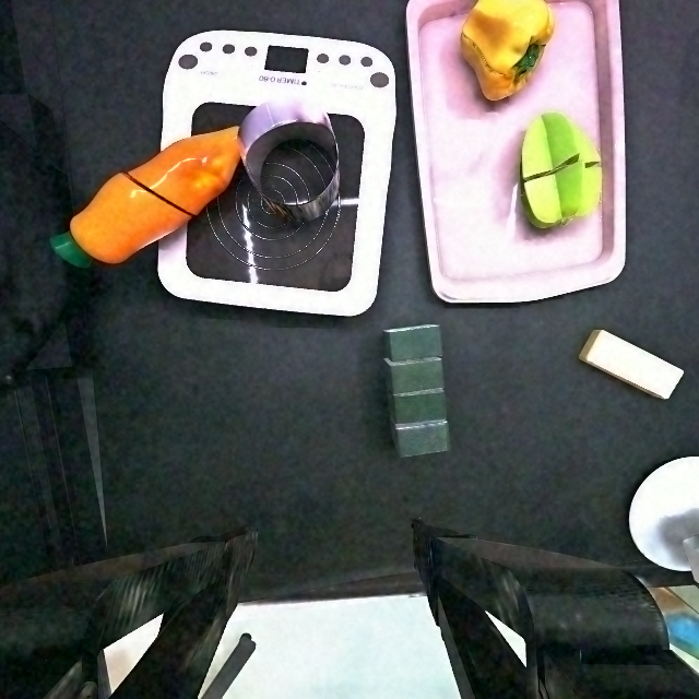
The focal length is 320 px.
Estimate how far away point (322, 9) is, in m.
0.233
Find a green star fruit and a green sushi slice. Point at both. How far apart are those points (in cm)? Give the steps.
Green star fruit: at (546, 209), depth ~ 21.9 cm
Green sushi slice: at (436, 435), depth ~ 22.9 cm
Gap in the image plane ~ 17.2 cm
Depth gap = 22.9 - 21.9 = 1.0 cm
Total distance = sqrt(gap in the image plane**2 + depth gap**2) = sqrt(17.2**2 + 1.0**2) = 17.2 cm
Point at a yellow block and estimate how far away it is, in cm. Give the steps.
Pixel: (647, 375)
Edges: (586, 342), (675, 386)
Apparent span = sqrt((675 - 586)**2 + (386 - 342)**2) = 99 px
Physical span ~ 7.8 cm
Distance = focal length * physical span / apparent span = 320 * 7.8 / 99 = 25.2 cm
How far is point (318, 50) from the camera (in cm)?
21.4
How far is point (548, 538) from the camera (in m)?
0.279
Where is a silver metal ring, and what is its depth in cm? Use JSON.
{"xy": [269, 125], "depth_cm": 14.2}
